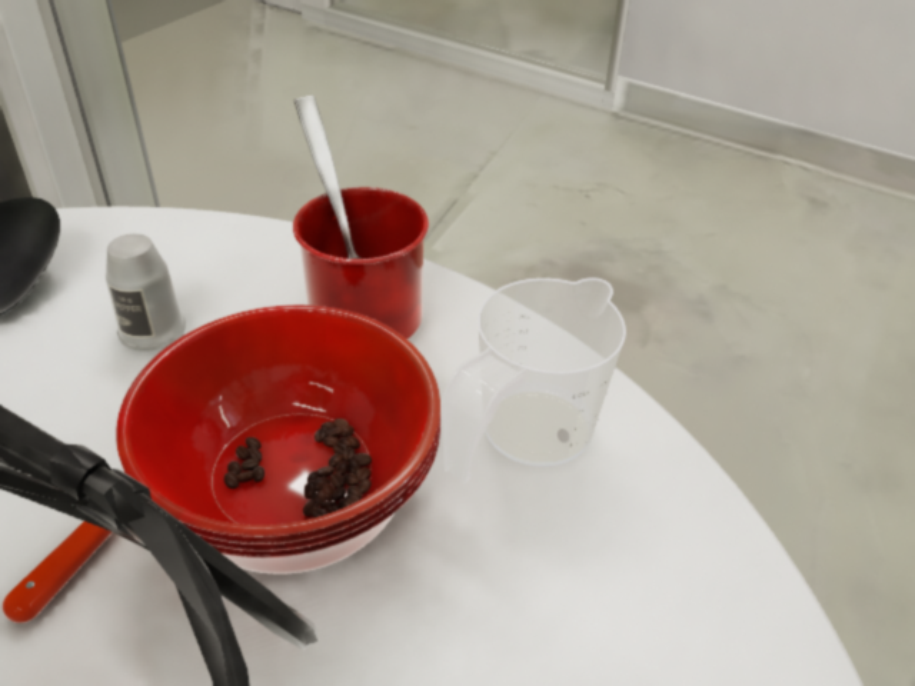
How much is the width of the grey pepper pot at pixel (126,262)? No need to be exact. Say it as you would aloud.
Four centimetres.
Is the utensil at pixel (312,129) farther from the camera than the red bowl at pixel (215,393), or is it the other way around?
The utensil.
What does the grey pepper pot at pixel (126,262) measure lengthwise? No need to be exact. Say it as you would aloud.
Eight centimetres.
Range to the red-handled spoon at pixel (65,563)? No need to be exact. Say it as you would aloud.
Forty-three centimetres.
